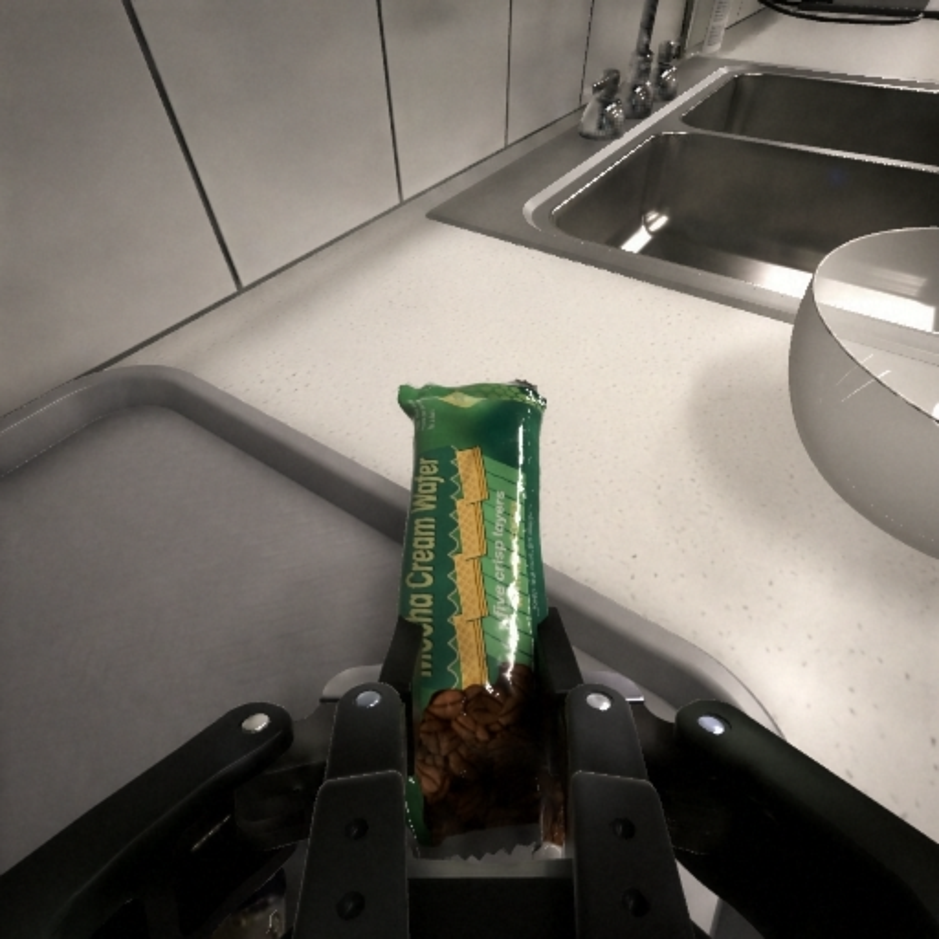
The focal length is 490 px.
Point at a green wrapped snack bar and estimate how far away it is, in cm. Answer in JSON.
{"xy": [503, 796], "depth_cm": 11.4}
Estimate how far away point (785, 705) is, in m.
0.192
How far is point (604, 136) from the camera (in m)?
0.613
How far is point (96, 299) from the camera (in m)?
0.314
